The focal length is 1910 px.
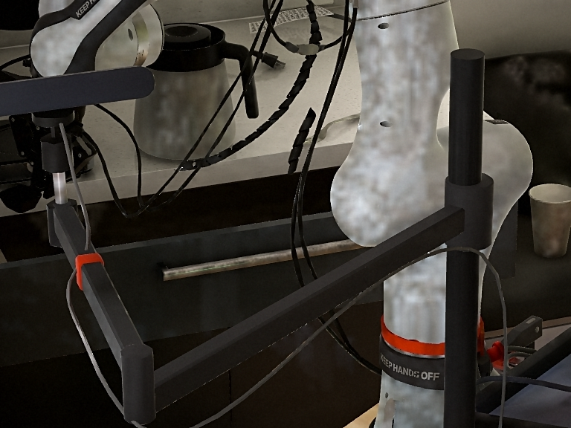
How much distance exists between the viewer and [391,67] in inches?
80.90

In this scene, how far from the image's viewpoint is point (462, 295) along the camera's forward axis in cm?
173.7

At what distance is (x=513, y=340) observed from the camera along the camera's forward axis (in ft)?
8.054

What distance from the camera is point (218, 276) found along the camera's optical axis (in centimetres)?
275.5

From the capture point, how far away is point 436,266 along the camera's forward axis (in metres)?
2.138

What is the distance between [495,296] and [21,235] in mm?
850

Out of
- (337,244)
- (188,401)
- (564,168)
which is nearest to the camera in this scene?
(337,244)

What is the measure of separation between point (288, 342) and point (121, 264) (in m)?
0.457

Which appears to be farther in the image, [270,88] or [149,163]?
[270,88]

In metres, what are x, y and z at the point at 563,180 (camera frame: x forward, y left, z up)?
(3.600, -0.524, 0.062)

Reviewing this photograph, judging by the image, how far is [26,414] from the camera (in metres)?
2.944

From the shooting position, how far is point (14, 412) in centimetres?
293.6

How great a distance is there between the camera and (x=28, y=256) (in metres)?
2.936

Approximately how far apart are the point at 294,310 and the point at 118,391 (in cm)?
150.4

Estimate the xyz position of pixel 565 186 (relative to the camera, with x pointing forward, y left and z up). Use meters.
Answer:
(3.461, -0.506, 0.049)

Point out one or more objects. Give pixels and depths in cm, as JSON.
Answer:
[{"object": "cup", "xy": [555, 197], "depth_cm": 347.5}]

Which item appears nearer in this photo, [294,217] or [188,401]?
[294,217]

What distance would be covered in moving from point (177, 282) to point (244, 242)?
0.112 meters
